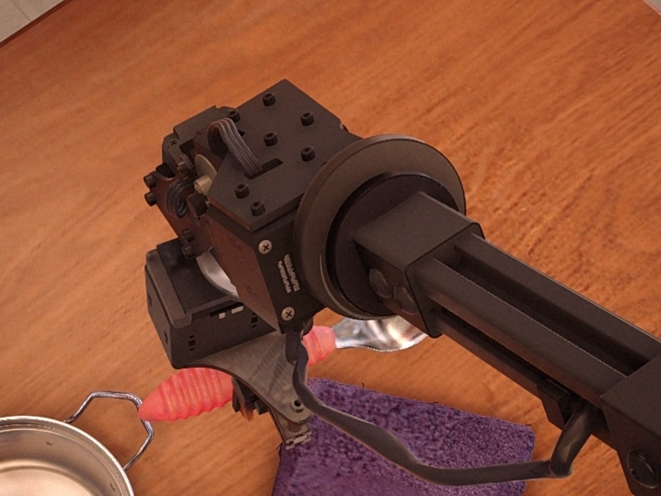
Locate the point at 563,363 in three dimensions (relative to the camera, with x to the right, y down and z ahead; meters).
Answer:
(0.052, 0.026, 0.365)

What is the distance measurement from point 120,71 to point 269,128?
1.063 feet

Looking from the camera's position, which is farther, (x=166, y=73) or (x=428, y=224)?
(x=166, y=73)

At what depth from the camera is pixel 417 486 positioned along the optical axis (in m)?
0.68

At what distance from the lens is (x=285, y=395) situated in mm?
589

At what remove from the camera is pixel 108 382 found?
0.71m

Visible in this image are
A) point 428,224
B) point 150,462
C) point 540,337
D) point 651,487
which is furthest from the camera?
point 150,462

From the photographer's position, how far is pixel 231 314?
1.880 feet

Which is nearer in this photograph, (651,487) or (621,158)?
(651,487)

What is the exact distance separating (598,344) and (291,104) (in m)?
0.15

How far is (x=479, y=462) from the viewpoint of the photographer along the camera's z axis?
69.1 cm

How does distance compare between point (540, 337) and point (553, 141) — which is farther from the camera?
point (553, 141)

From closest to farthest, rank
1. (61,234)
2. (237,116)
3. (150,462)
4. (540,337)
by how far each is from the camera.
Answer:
(540,337) → (237,116) → (150,462) → (61,234)

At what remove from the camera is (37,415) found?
707 mm

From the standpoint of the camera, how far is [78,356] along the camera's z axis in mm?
721

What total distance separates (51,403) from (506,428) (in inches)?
7.73

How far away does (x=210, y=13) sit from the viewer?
0.81 meters

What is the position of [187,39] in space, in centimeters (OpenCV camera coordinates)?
(-7.0, -10.2, 80.3)

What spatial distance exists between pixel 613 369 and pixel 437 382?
367 mm

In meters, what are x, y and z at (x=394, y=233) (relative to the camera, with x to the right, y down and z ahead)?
(0.017, -0.004, 0.429)

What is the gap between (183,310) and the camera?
0.56m

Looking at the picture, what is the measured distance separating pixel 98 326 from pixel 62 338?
0.055 ft

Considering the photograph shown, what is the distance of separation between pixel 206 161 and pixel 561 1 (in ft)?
1.22
